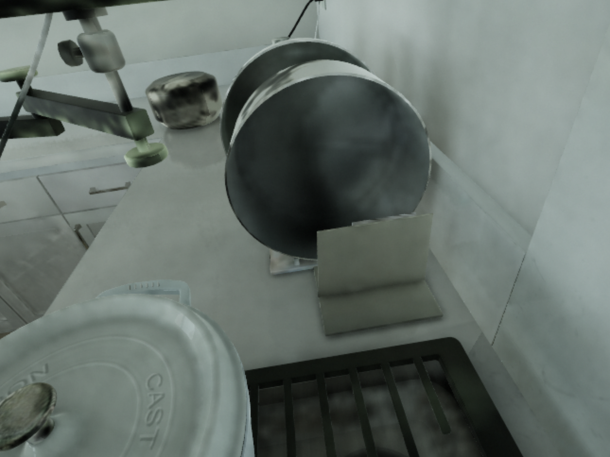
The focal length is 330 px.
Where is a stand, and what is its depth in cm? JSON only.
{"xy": [355, 278], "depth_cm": 47.2}
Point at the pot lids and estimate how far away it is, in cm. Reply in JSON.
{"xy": [339, 164], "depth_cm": 57.7}
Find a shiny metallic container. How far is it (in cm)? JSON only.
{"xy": [195, 105], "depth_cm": 112.2}
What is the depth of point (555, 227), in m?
0.271
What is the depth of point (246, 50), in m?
1.598
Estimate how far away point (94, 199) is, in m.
1.267
